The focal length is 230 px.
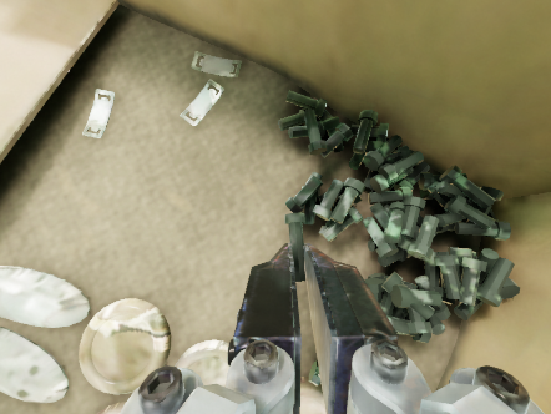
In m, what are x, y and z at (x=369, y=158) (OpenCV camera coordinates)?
(0.045, -0.023, 0.108)

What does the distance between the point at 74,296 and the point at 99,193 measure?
0.179ft

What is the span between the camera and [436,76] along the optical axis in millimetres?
81

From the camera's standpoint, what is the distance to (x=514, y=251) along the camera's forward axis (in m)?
0.105

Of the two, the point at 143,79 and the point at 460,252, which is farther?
the point at 143,79

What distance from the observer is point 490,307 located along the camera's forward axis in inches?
4.24

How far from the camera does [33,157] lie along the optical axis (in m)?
0.137

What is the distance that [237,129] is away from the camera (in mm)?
136

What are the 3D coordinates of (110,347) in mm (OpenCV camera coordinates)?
(-81, 69, 119)

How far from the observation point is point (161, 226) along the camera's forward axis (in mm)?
131

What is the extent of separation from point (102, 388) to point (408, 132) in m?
0.196

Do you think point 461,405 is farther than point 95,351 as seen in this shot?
No

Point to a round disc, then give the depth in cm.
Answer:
[135, 327], 12.1 cm

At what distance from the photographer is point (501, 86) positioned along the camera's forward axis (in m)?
0.071

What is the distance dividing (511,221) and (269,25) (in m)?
0.151

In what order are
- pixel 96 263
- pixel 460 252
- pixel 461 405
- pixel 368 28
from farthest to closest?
1. pixel 96 263
2. pixel 460 252
3. pixel 368 28
4. pixel 461 405

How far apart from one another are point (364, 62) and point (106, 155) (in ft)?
0.470

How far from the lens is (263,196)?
13.1 centimetres
